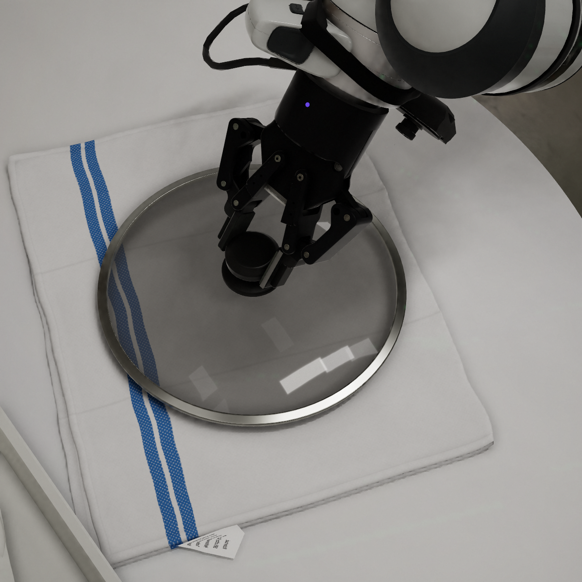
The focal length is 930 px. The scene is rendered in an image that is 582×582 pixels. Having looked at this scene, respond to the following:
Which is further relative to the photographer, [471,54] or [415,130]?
[415,130]

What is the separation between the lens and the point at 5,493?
27.75 inches

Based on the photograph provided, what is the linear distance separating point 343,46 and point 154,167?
0.298 metres

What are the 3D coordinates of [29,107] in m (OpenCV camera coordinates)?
(-0.259, -0.182, 0.920)

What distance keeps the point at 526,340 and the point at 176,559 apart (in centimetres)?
34.7

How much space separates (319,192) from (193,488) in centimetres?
24.6

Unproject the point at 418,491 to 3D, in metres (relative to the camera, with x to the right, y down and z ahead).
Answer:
(0.099, 0.156, 0.724)

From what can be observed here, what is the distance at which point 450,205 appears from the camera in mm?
876

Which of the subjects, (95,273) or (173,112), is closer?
(95,273)

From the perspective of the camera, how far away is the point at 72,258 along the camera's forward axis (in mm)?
820

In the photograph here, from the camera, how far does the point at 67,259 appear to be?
2.686 ft

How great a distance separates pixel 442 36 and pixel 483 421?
35.2cm

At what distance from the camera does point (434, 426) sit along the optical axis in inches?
29.53

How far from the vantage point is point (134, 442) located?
2.399 feet

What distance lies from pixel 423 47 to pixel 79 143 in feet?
1.515

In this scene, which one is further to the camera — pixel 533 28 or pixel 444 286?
pixel 444 286

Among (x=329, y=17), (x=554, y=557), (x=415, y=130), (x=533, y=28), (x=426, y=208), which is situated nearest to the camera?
(x=533, y=28)

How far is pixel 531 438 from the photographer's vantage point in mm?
752

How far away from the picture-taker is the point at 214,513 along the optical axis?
703mm

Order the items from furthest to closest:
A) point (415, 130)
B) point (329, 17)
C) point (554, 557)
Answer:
point (415, 130)
point (554, 557)
point (329, 17)

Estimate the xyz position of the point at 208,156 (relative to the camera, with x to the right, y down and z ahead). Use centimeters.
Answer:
(-7.9, -12.9, 89.0)

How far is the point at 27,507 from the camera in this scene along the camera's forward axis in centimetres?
70.0

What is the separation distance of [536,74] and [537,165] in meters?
0.347
